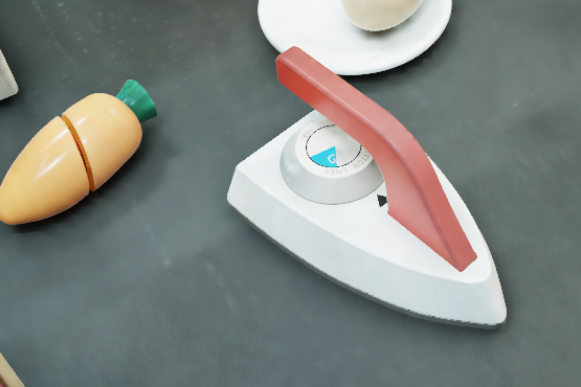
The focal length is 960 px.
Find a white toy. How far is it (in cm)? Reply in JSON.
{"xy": [376, 212], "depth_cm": 39.1}
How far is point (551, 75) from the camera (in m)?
0.473
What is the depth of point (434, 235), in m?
0.369
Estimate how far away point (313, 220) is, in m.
0.390
